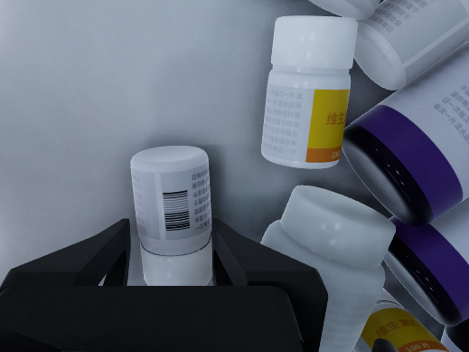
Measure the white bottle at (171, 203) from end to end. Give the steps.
Real span ≈ 4.4 cm
Edges: (168, 145), (174, 254)
Span in pixels = √((174 − 168)² + (254 − 145)²) = 109 px
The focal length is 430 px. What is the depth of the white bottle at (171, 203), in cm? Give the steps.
Distance = focal length × real span ÷ span in pixels = 430 × 4.4 ÷ 109 = 17.4 cm
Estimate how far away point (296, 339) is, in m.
0.09
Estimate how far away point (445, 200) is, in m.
0.15
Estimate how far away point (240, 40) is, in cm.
17.4
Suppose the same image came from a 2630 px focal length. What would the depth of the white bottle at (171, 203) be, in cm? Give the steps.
Distance = focal length × real span ÷ span in pixels = 2630 × 4.4 ÷ 109 = 106.2 cm
